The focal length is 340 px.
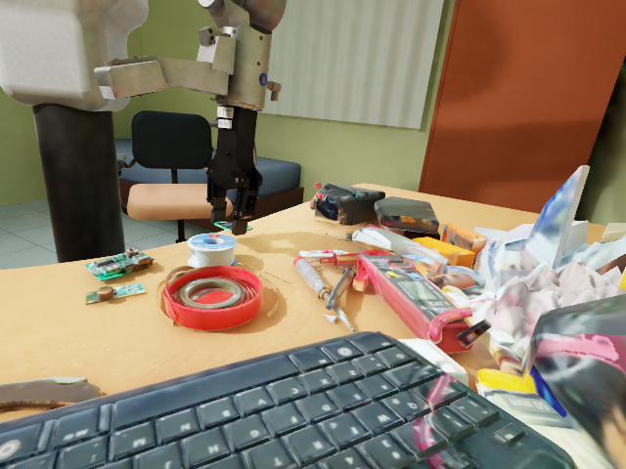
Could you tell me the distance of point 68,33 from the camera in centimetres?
56.0

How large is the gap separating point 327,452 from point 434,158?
54.14 inches

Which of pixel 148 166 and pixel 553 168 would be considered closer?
pixel 553 168

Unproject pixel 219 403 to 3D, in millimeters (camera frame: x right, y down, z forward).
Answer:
(-49, 88, 177)

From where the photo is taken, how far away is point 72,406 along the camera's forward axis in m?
0.179

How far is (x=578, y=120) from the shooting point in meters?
1.133

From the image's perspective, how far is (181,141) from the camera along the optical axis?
5.828 ft

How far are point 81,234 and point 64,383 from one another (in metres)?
0.584

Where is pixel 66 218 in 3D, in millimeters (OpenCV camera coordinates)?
(-488, -32, 674)

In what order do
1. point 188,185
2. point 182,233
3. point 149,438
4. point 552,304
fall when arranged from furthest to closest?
point 188,185
point 182,233
point 552,304
point 149,438

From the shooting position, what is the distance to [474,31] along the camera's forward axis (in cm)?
120.4

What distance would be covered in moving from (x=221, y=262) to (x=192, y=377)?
7.23 inches

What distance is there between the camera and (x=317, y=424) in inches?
6.54

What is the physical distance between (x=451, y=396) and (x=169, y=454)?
0.142m

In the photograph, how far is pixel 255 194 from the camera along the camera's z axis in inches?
16.08

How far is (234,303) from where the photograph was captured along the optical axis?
30.1cm

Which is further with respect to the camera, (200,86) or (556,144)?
(556,144)
